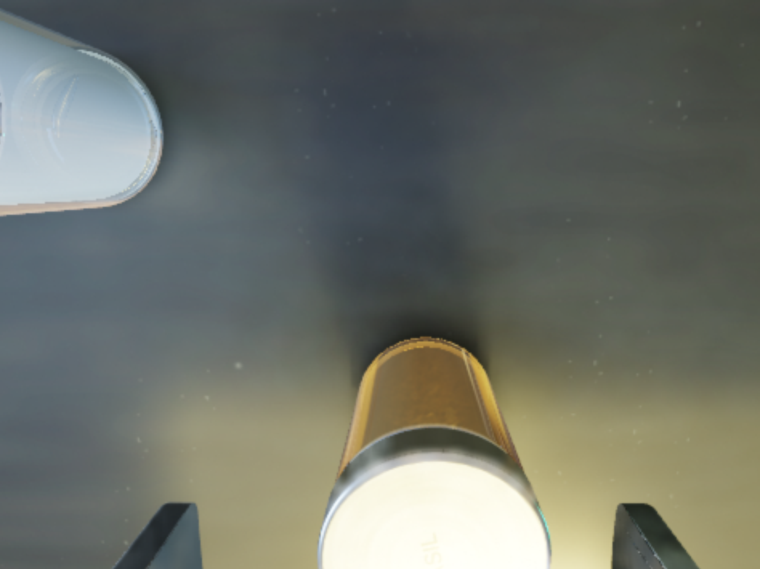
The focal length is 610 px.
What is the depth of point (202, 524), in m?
0.214
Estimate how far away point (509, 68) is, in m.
0.176
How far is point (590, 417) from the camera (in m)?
0.204
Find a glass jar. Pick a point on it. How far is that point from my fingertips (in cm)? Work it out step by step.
Where the fingertips would meet: at (406, 513), depth: about 13.6 cm
Glass jar: at (90, 117), depth: about 13.6 cm
Ahead = object depth - fingertip depth = 13.6 - 13.6 = 0.0 cm
Right of the fingertips: about -7.1 cm
Down from the fingertips: about -8.8 cm
Total distance = sqrt(ahead^2 + right^2 + down^2) = sqrt(0.0^2 + (-7.1)^2 + (-8.8)^2) = 11.3 cm
